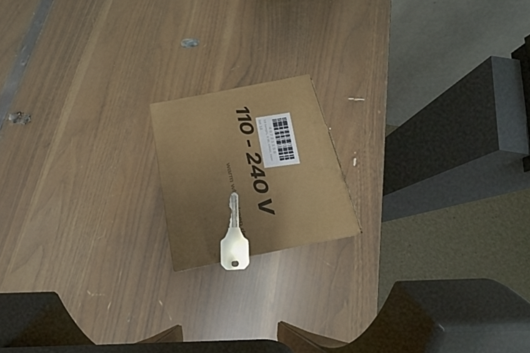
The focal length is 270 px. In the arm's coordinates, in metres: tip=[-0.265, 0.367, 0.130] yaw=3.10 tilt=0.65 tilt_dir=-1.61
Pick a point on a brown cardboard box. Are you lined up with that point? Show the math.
Brown cardboard box: pixel (276, 135)
Spot straight below the gripper: (229, 295)
Gap right in the picture ≈ 0.044 m
Gap up in the picture ≈ 0.141 m
Picture right, in the arm's axes = (cos(yaw), sin(yaw)) = (cos(3.10), sin(3.10)) = (-0.999, 0.042)
Picture up, in the arm's axes = (-sin(yaw), cos(yaw)) = (-0.042, -0.999)
Move = gap right × picture right + gap up × picture up = 0.044 × (-0.999, 0.042) + 0.141 × (-0.042, -0.999) = (-0.050, -0.139) m
Goal = tip + move = (-0.265, 0.367) + (-0.050, -0.139) = (-0.315, 0.228) m
Distance to move = √((-0.050)² + (-0.139)²) = 0.148 m
Lined up (within 0.02 m)? 0.148 ≥ 0.02, so no
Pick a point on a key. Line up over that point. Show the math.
Key: pixel (228, 247)
Spot straight below the gripper: (229, 295)
Gap right in the picture ≈ 0.000 m
Gap up in the picture ≈ 0.047 m
Picture right, in the arm's axes = (cos(yaw), sin(yaw)) = (cos(3.10), sin(3.10)) = (-0.999, 0.042)
Picture up, in the arm's axes = (-sin(yaw), cos(yaw)) = (-0.042, -0.999)
Move = gap right × picture right + gap up × picture up = 0.000 × (-0.999, 0.042) + 0.047 × (-0.042, -0.999) = (-0.002, -0.047) m
Goal = tip + move = (-0.265, 0.367) + (-0.002, -0.047) = (-0.267, 0.320) m
Distance to move = √((-0.002)² + (-0.047)²) = 0.047 m
Lined up already (within 0.02 m)? 0.047 ≥ 0.02, so no
